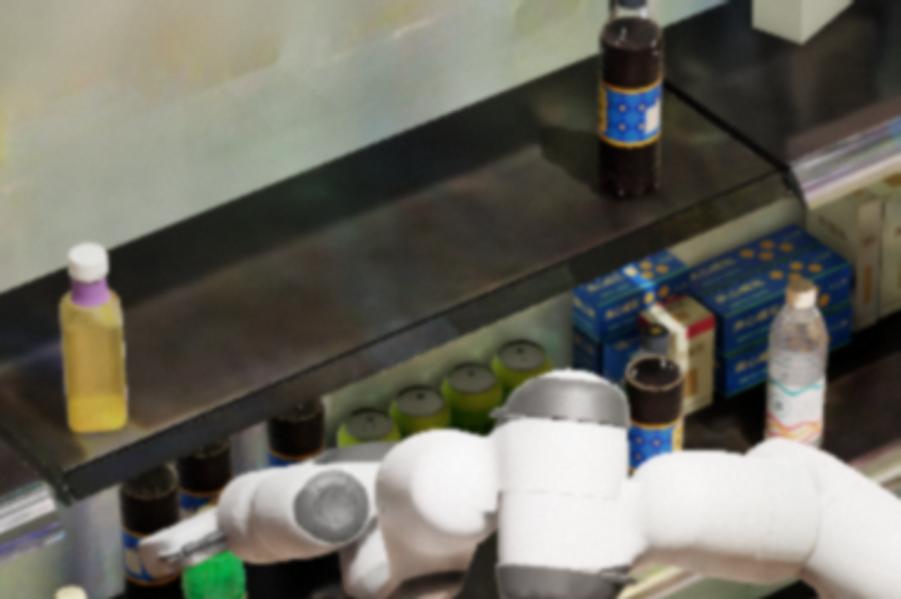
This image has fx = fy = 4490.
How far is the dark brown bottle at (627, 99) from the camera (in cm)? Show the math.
Actual size ≈ 6.0 cm
Edges: (599, 99), (660, 100)
Size in the image = √((660 − 599)² + (100 − 99)²) = 61 px
Depth = focal length × actual size / size in the image = 4490 × 6.0 / 61 = 441.6 cm
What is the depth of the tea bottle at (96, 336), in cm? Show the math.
Actual size ≈ 5.6 cm
Edges: (61, 339), (122, 335)
Size in the image = √((122 − 61)² + (339 − 335)²) = 61 px
Depth = focal length × actual size / size in the image = 4490 × 5.6 / 61 = 412.2 cm
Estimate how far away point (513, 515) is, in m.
3.868
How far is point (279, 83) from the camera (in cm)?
449.9
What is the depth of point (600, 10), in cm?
471.4
